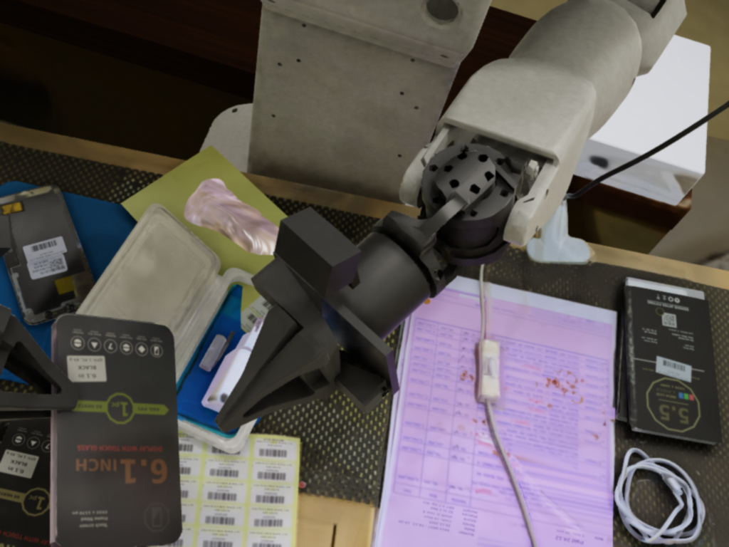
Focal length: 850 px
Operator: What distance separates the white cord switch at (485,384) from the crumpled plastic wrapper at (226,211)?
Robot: 306 millimetres
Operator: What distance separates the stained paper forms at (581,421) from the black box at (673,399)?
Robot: 97 millimetres
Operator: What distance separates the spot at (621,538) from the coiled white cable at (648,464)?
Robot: 75 millimetres
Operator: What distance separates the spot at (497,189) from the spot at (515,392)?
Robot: 333 millimetres
